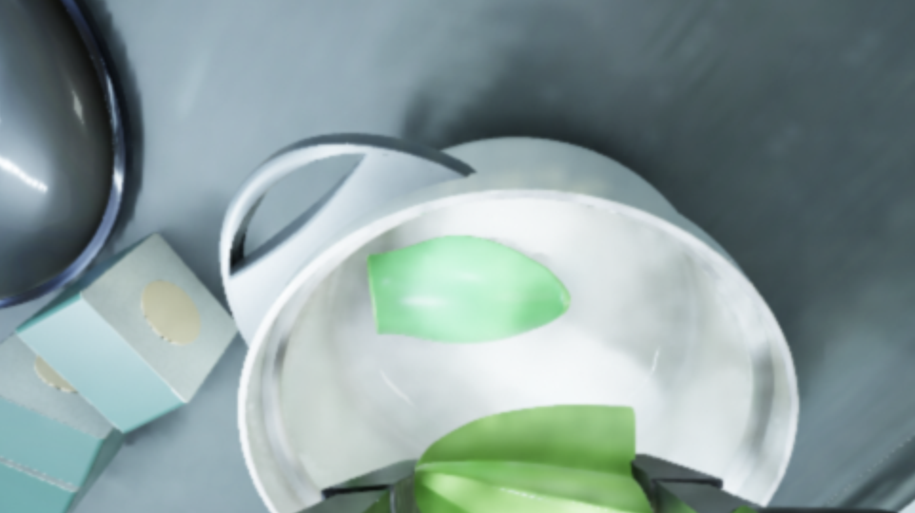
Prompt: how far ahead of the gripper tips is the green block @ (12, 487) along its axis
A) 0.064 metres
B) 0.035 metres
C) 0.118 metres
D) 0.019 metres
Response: D) 0.019 metres

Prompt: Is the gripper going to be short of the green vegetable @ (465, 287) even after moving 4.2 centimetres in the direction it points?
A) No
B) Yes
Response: A) No

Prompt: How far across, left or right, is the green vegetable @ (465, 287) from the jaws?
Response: 0.015 metres left

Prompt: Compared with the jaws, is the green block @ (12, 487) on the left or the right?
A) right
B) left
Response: B) left

